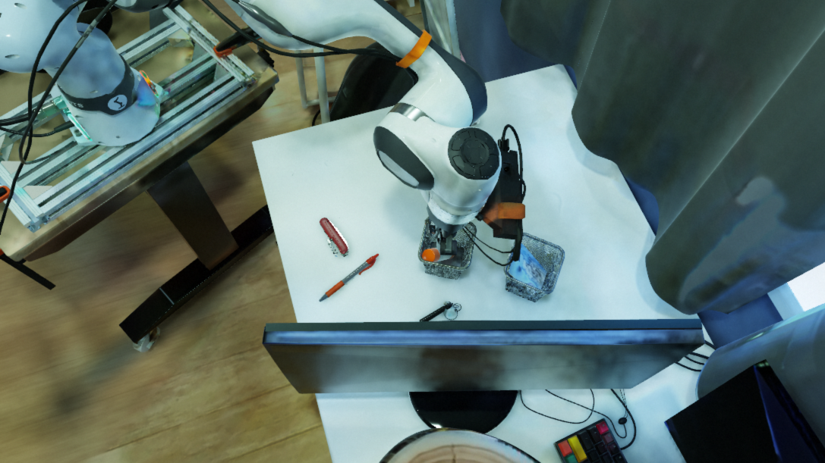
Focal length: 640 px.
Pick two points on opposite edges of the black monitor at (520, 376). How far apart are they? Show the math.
Physical span ≈ 56.2 cm
Opposite edges: (286, 378), (654, 375)
Apparent span = √((654 − 286)² + (378 − 375)²) = 368 px
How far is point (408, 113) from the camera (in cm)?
83.8
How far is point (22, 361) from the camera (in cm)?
178.2
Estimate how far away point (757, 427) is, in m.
0.875
